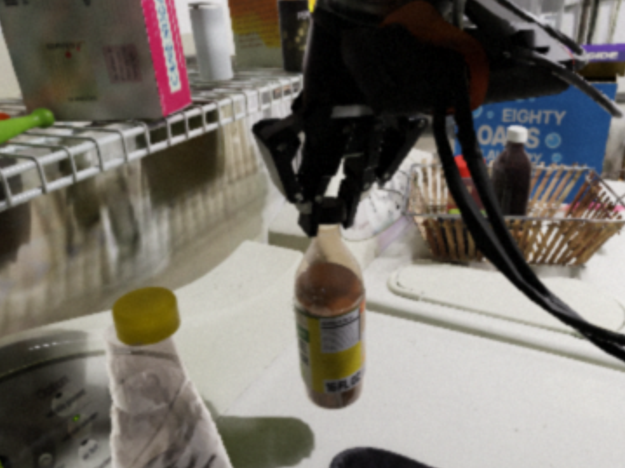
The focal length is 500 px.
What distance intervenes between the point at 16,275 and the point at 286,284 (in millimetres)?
367

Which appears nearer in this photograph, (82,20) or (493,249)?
(493,249)

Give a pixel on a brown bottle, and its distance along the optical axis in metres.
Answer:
[338,298], 0.406 metres

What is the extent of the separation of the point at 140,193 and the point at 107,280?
0.513 feet

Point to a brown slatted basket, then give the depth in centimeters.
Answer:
(610, 227), 69.6 centimeters

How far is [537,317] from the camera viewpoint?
0.641 m

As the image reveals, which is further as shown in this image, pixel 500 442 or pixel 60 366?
pixel 500 442

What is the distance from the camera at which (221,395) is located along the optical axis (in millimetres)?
539

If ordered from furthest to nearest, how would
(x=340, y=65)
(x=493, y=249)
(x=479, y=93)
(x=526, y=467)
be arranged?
(x=526, y=467) > (x=340, y=65) > (x=479, y=93) > (x=493, y=249)

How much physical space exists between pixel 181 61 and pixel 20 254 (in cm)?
40.6

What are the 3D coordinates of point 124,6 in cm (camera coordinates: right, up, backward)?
(-14.4, 17.5, -39.2)

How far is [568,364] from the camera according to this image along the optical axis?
0.572m

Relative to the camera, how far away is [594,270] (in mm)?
751

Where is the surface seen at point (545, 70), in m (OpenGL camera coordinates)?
(0.124, 0.087, -0.262)

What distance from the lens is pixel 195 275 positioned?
40.74 inches

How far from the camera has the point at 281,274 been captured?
0.672m

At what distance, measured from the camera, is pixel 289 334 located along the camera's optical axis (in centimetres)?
64.6

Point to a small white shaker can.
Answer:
(206, 21)

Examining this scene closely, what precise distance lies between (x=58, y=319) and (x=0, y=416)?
0.401 m

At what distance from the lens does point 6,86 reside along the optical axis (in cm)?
64.9
